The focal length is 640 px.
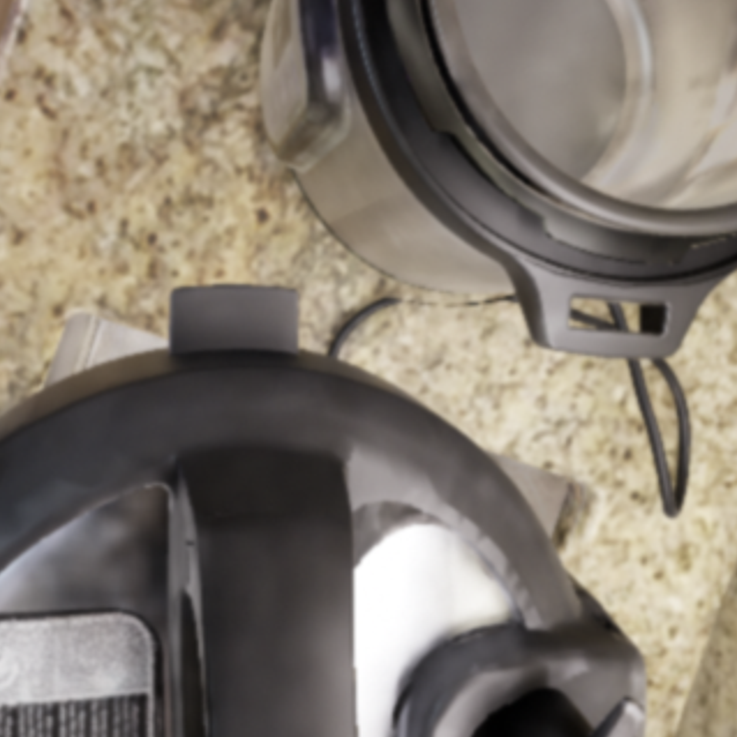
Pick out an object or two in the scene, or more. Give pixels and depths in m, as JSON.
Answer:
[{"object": "black power cord", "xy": [668, 497], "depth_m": 0.454}]

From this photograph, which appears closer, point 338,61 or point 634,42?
point 338,61

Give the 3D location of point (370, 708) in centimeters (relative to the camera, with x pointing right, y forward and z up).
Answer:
(-0.2, 17.3, -8.7)

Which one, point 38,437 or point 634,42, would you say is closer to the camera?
point 38,437

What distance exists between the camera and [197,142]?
0.389 m

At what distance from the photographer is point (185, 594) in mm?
141

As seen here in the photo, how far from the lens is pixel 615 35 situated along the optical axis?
1.251 ft

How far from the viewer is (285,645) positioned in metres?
0.124

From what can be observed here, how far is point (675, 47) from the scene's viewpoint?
0.373 m

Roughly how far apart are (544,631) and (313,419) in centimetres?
9.0

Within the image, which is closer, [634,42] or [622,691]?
[622,691]

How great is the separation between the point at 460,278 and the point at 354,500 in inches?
7.32

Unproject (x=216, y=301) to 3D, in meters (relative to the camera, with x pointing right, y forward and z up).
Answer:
(-0.045, 0.176, 0.020)

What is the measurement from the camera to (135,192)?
0.380 metres

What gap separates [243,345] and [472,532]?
0.080m

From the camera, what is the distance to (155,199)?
38.4cm

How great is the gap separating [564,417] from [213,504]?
1.278 feet

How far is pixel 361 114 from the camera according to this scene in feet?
0.807
